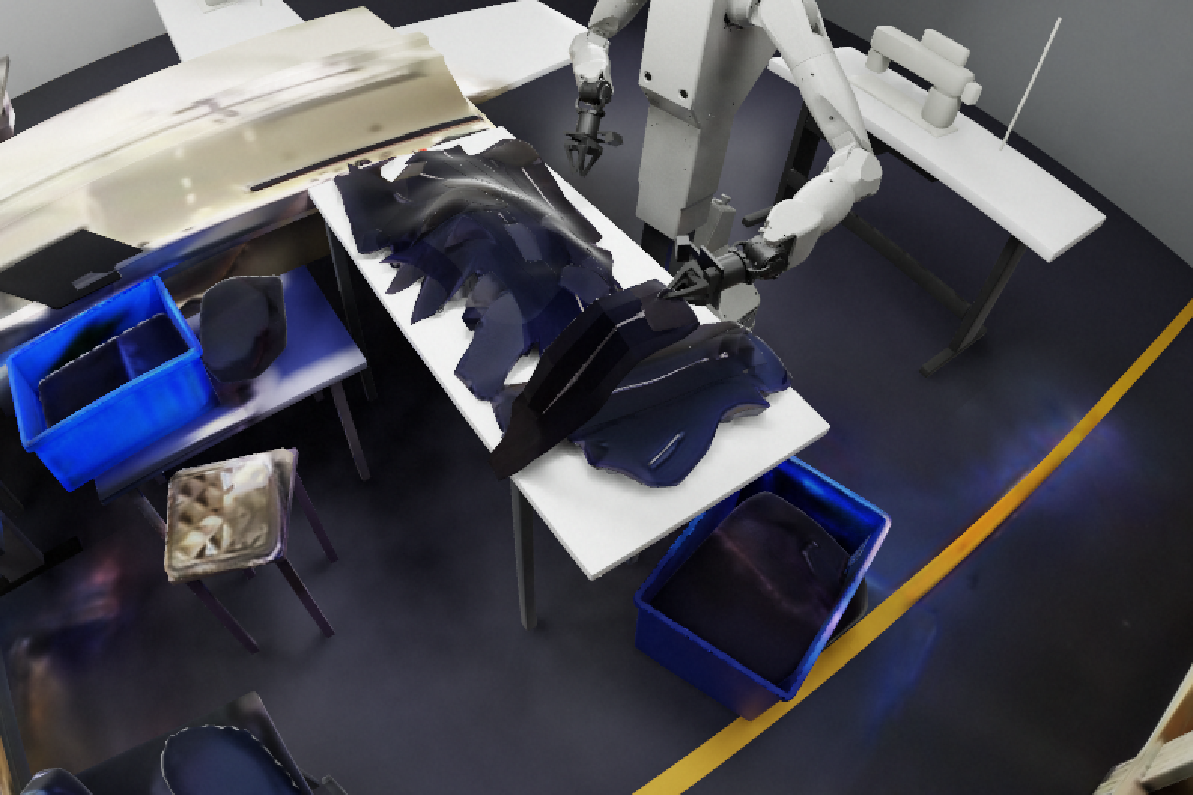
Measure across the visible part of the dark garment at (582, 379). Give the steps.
Actual size ≈ 14.3 cm
Opposite edges: (552, 343), (604, 404)
Size in pixels = √((604 − 552)² + (404 − 343)²) = 80 px
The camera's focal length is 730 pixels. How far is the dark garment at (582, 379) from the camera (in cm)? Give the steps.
Depth = focal length × actual size / size in pixels = 730 × 14.3 / 80 = 130.5 cm
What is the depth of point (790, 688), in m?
1.696
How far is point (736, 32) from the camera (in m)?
1.620
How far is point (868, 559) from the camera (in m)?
1.946
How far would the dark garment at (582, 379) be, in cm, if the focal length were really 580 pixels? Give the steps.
Depth = focal length × actual size / size in pixels = 580 × 14.3 / 80 = 103.7 cm
